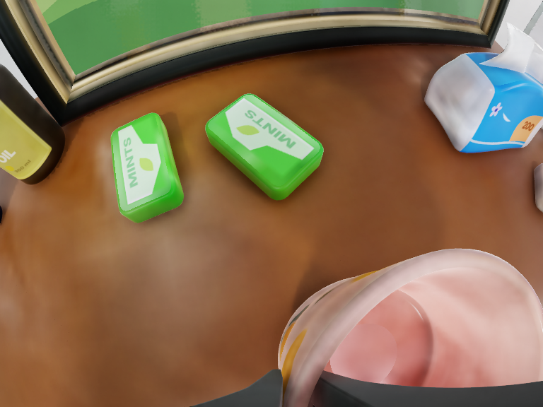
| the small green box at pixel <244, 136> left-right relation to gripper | Left. |
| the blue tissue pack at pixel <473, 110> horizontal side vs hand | Right. |
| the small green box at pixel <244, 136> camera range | 7.5 inches. |
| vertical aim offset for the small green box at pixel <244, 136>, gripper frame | Up: 4.8 inches. |
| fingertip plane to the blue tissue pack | 2.9 inches. |
